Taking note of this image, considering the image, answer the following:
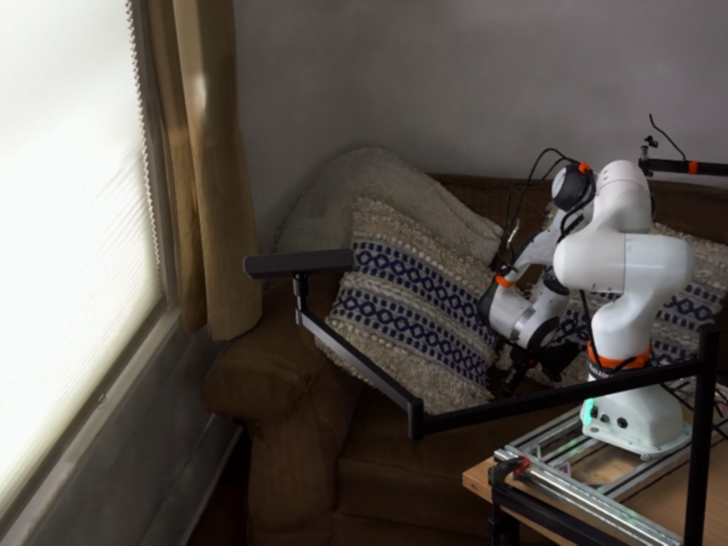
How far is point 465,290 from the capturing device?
3253 millimetres

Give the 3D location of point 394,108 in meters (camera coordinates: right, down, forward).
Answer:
(0.086, -0.458, 3.674)

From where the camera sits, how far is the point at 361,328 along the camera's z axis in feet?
10.06

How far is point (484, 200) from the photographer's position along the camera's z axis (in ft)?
11.33

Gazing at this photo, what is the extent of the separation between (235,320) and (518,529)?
862 mm

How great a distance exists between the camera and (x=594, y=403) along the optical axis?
2.53 meters

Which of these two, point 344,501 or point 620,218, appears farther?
point 344,501

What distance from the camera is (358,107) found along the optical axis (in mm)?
3693

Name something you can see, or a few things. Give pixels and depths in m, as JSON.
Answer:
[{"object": "tan curtain", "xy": [208, 128], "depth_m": 2.809}]

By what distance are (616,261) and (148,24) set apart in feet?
3.69

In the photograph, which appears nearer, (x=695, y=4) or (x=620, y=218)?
(x=620, y=218)

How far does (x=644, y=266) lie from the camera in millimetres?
2389

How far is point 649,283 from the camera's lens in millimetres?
2399

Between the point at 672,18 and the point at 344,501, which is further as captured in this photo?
the point at 672,18

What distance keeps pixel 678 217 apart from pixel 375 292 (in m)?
0.81

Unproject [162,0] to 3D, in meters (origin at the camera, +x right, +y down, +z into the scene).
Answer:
(-0.421, -0.570, 2.755)

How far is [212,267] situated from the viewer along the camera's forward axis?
9.613ft

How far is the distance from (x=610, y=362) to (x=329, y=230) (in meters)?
1.12
